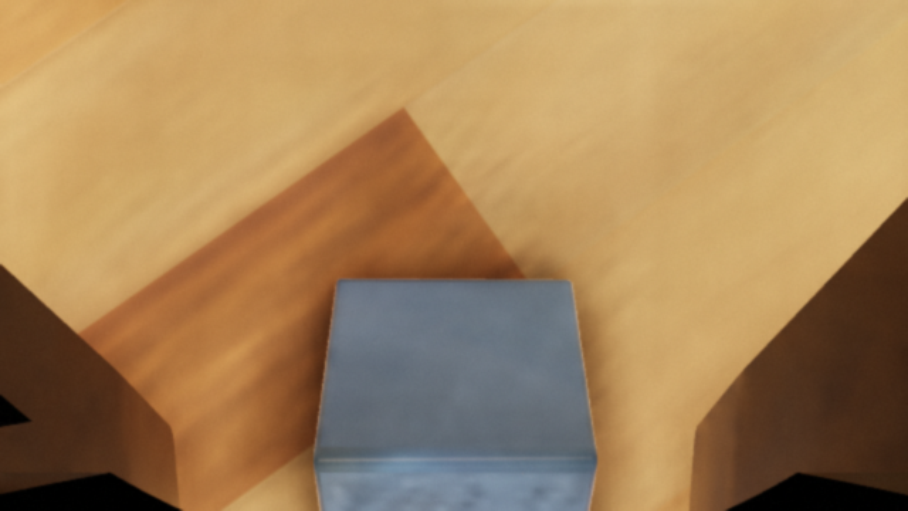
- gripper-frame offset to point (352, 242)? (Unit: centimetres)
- Shift 1.1 cm left, 2.0 cm up and 2.3 cm forward.
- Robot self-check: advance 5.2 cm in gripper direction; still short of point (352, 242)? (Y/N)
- N
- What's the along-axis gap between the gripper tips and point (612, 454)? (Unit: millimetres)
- I'd say 14 mm.
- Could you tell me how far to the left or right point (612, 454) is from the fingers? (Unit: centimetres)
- It's 2.2 cm right.
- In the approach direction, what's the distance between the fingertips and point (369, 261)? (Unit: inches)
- Around 0.9 in forward.
